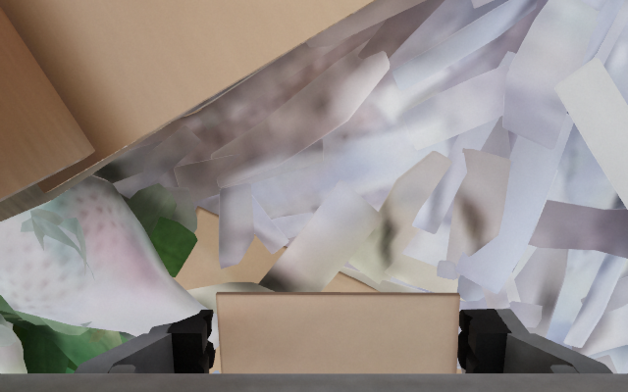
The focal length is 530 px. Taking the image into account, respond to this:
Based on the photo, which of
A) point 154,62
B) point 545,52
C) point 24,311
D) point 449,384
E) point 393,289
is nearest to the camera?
point 154,62

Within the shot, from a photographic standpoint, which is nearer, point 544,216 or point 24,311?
point 24,311

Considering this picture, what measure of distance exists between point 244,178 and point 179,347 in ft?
0.218

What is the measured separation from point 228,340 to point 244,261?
4.8 cm

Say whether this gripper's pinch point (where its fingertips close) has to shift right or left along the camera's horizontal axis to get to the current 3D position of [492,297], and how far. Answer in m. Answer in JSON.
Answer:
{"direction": "right", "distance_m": 0.061}

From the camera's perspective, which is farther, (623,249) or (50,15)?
(623,249)

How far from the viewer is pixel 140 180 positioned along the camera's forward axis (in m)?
0.195

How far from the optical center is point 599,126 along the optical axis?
0.165 metres

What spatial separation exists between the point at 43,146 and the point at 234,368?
0.113 m

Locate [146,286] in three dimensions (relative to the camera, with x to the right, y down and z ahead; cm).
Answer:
(-4.4, 2.4, 14.0)

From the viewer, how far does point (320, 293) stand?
154 mm

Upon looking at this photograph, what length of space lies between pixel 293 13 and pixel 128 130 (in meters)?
0.029

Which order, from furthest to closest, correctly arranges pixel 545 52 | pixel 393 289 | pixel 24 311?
pixel 393 289 > pixel 545 52 > pixel 24 311

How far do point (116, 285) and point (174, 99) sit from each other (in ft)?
0.244

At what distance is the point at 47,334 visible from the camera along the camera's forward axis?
19.8 centimetres

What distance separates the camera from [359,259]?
0.200 meters

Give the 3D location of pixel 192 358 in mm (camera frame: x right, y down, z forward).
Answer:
(-33, 44, 145)

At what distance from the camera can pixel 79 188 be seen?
0.130 meters

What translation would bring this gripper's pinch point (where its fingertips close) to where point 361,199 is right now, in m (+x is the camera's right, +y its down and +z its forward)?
(0.010, -0.039, 0.026)

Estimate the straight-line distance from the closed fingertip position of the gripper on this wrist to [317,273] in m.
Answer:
0.038

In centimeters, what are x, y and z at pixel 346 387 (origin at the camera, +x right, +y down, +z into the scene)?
(0.6, 3.8, 10.4)

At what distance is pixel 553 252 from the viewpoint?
0.205 metres

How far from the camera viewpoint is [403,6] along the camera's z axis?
0.159 metres

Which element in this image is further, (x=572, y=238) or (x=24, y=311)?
(x=572, y=238)

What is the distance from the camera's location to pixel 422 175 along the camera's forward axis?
193mm

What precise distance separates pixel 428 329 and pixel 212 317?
6.3cm

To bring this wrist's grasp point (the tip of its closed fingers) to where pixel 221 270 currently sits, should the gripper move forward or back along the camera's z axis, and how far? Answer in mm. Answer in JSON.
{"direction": "forward", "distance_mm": 40}
